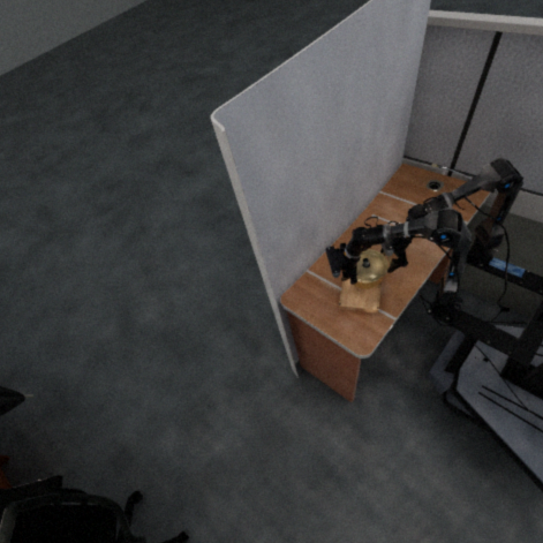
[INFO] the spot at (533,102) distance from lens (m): 1.28
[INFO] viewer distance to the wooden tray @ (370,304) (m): 1.24
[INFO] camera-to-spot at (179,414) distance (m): 1.84
